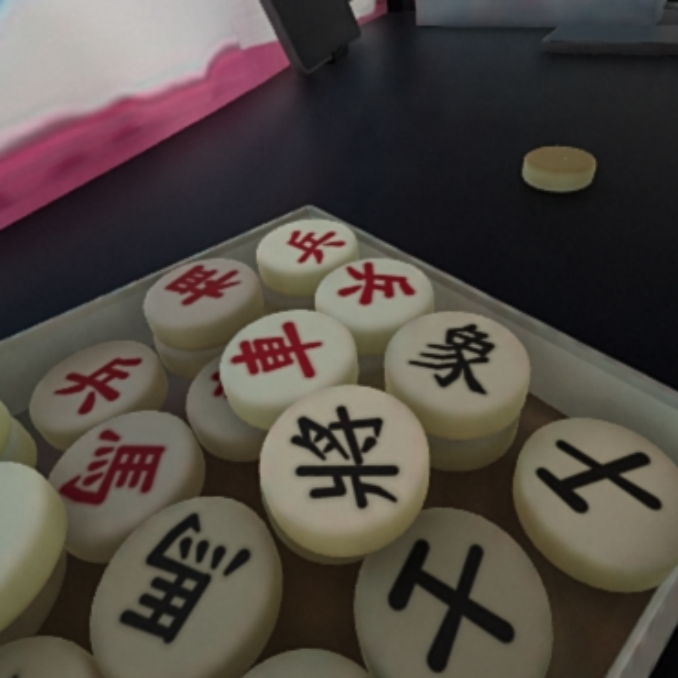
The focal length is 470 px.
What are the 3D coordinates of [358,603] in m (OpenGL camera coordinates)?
(0.003, -0.036, -0.068)

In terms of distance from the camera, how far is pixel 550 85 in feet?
0.91

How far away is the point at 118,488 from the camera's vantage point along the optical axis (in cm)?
8.5

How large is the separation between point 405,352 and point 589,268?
8.4cm

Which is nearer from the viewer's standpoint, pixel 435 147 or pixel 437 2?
pixel 435 147

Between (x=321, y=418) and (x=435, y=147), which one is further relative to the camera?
(x=435, y=147)

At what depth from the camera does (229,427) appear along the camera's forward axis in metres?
0.09

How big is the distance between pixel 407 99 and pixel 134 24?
15.6cm

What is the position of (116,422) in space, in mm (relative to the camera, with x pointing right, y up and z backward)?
(-43, -16, -96)

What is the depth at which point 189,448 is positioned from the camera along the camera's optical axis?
3.54 inches

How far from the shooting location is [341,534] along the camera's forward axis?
0.07m

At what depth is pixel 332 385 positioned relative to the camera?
0.279ft

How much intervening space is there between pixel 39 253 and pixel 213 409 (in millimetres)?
130

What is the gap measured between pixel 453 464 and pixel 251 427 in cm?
3.8

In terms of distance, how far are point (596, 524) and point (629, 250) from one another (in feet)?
0.34

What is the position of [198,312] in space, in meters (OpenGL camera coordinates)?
(-0.030, 0.006, -0.103)

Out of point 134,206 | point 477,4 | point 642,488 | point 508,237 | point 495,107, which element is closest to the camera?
point 642,488

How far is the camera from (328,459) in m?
0.07

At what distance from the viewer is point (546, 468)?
0.08m

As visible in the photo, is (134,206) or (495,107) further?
(495,107)

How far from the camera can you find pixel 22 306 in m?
0.15

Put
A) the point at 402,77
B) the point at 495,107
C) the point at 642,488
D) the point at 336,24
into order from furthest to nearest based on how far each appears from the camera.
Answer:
the point at 336,24 > the point at 402,77 > the point at 495,107 > the point at 642,488

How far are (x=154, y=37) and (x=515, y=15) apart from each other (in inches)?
13.85
